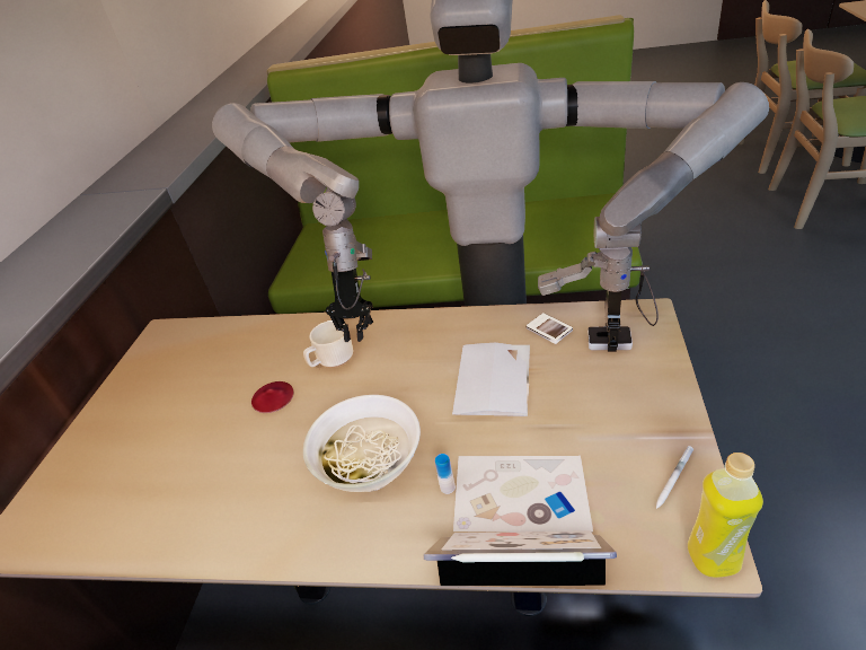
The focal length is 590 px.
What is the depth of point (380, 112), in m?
1.295
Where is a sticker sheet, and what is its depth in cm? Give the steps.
Pixel: (477, 544)
Edge pixels: (447, 541), (595, 539)
Size in the image = √((595 - 447)² + (541 - 539)²) = 148 px
Actual size ≈ 21.7 cm
Distance from the camera = focal length × actual size / size in the image = 590 × 21.7 / 148 = 86.5 cm
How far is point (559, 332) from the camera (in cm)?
131.7
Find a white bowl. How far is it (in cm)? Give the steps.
Pixel: (333, 449)
Edge pixels: (303, 443), (418, 443)
Size in the image = 418 - 303 = 115 px
Actual size ≈ 20.5 cm
Distance from the camera = focal length × actual size / size in the image = 590 × 20.5 / 115 = 105.2 cm
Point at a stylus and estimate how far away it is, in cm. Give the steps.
Pixel: (515, 555)
Edge pixels: (451, 558), (584, 556)
Size in the image = √((584 - 451)² + (558 - 556)²) = 133 px
Actual size ≈ 17.1 cm
Distance from the camera = focal length × actual size / size in the image = 590 × 17.1 / 133 = 75.9 cm
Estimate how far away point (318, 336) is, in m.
1.352
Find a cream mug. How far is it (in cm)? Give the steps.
Pixel: (341, 353)
Edge pixels: (310, 332), (342, 364)
Size in the image = √((342 - 310)² + (364 - 332)²) = 45 px
Actual size ≈ 10.2 cm
Distance from the camera = focal length × actual size / size in the image = 590 × 10.2 / 45 = 133.7 cm
